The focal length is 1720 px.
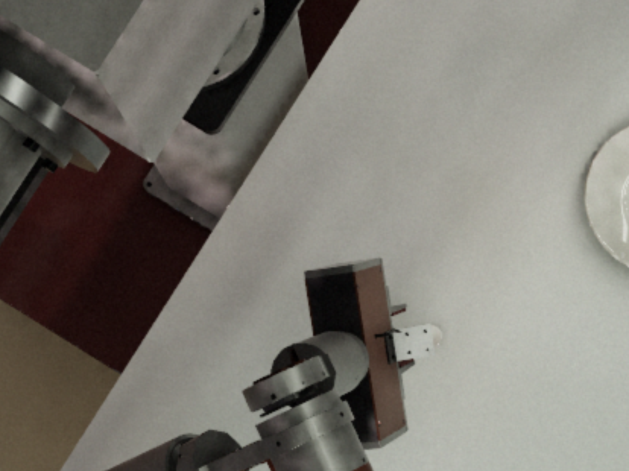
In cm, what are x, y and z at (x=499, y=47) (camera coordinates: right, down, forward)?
(17.7, -18.0, 165.6)

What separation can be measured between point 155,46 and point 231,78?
1.130 feet

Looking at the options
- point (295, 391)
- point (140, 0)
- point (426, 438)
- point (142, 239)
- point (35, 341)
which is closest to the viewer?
point (140, 0)

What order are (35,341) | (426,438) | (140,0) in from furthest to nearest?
(35,341) > (426,438) > (140,0)

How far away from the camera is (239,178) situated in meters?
1.703

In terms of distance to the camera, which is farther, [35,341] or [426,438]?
[35,341]

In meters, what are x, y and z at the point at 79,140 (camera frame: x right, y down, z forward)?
(-0.148, -0.060, 1.091)

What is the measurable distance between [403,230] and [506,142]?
130 mm

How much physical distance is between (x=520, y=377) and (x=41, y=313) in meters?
0.680

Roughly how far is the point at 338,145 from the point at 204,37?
0.441 meters

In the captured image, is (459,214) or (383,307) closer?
(383,307)

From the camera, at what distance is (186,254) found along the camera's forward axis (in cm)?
205.0

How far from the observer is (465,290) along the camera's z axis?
161.8 centimetres

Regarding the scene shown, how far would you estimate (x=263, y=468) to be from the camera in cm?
159.8

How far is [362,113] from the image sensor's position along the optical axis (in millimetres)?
1650

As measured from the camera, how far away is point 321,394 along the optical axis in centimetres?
130.8

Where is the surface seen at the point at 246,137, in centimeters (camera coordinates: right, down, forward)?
(-6.3, -9.1, 161.1)

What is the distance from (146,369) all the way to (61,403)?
0.755 m

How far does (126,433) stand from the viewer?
1.608m

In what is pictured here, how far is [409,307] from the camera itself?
1.617 meters

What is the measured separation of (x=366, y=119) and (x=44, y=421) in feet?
2.899

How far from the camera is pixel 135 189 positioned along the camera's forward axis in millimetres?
2066
